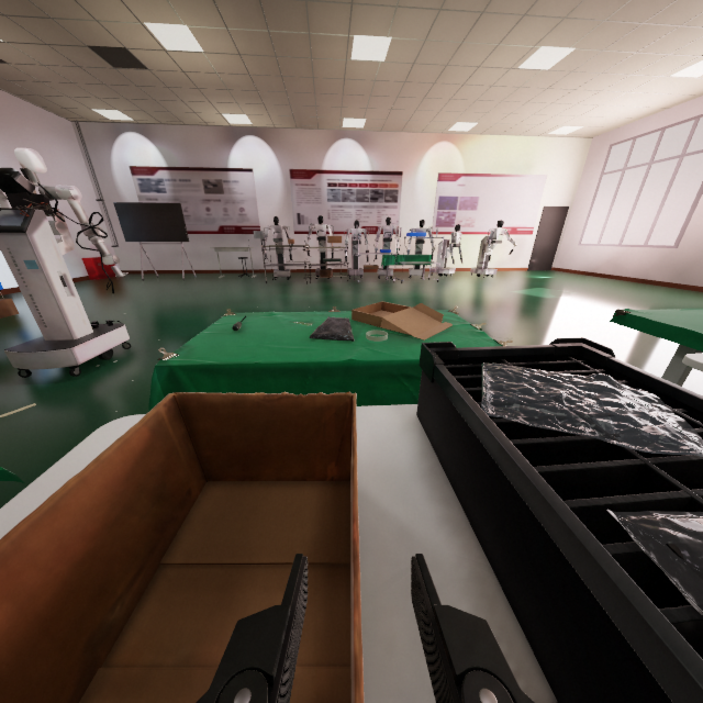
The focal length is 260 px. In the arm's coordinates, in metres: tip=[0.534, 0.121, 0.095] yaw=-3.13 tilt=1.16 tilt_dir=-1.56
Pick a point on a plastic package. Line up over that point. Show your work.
Plastic package: pixel (576, 398)
Spot straight below the gripper: (358, 625)
Error right in the image ~ 0.288 m
Error up in the image ~ 0.221 m
Image right, in the arm's axes = (cos(yaw), sin(yaw)) = (cos(-3.13), sin(-3.13)) = (-1.000, -0.012)
Image up, in the arm's axes = (-sin(yaw), cos(yaw)) = (0.012, -1.000)
Move = error right * image right + error up * image up = 0.288 * (-1.000, -0.012) + 0.221 * (0.012, -1.000) = (-0.285, -0.224) m
New position = tip + move = (0.534, 0.121) + (-0.285, -0.224) = (0.249, -0.103) m
Distance to move = sqrt((-0.285)**2 + (-0.224)**2) = 0.362 m
Lined up to begin with (within 0.02 m)? 0.362 >= 0.02, so no
